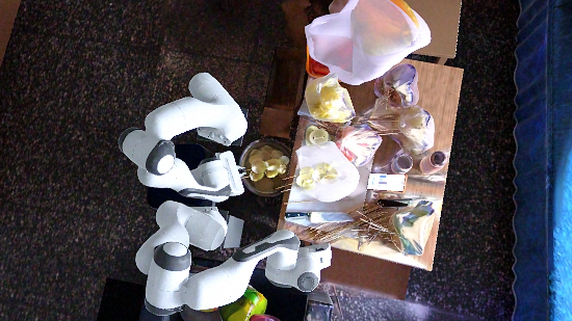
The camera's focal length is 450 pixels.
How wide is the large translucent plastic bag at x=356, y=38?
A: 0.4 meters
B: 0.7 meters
A
